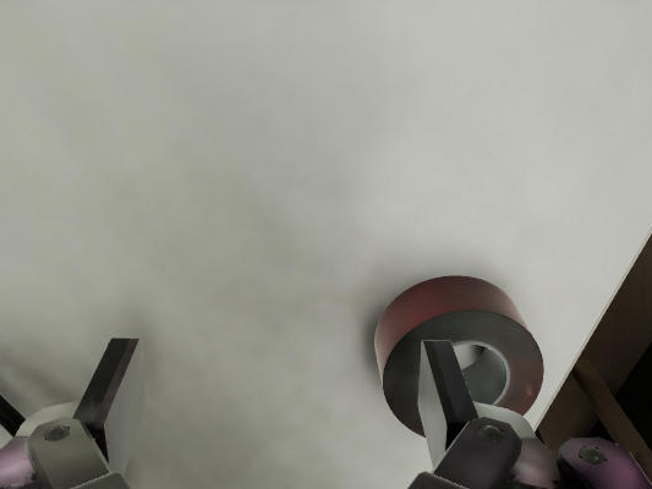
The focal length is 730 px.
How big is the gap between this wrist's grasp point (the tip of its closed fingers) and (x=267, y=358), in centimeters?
5.9

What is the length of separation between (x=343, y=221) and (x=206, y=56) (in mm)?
67

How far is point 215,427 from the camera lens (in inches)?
10.61

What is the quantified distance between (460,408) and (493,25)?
11.5 centimetres

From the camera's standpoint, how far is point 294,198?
0.233 metres

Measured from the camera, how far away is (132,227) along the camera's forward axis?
23.5 centimetres

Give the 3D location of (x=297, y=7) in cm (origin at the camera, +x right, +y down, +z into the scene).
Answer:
(-0.8, -6.8, 20.9)

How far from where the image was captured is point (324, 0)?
209 mm

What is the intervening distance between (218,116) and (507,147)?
0.090 metres

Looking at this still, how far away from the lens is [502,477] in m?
0.137

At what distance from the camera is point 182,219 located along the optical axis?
0.235 m

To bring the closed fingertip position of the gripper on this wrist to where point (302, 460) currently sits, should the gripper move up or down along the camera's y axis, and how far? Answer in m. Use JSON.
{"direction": "down", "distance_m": 0.053}

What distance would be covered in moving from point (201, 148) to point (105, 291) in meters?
0.061

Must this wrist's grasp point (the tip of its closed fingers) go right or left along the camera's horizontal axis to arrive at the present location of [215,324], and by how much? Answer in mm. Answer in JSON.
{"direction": "left", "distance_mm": 26}

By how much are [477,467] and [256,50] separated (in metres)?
0.134

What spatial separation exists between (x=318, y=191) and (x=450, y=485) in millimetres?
123

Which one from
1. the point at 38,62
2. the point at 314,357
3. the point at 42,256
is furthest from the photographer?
the point at 314,357

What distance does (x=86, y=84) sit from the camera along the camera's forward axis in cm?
21.6

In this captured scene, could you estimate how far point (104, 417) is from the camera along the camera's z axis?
15.4cm

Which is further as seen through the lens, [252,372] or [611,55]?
[252,372]

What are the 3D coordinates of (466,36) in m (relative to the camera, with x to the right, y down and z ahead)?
(0.041, -0.061, 0.214)

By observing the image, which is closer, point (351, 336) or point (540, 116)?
point (540, 116)

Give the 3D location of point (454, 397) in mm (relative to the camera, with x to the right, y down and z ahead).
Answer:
(29, 34, 164)

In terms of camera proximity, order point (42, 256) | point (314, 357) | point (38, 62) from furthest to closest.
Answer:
point (314, 357) → point (42, 256) → point (38, 62)

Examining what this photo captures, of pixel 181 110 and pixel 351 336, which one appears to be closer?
pixel 181 110

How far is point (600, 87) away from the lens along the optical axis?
222 millimetres

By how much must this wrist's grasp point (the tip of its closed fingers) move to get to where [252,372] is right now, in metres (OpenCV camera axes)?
(-0.014, 0.016, 0.060)
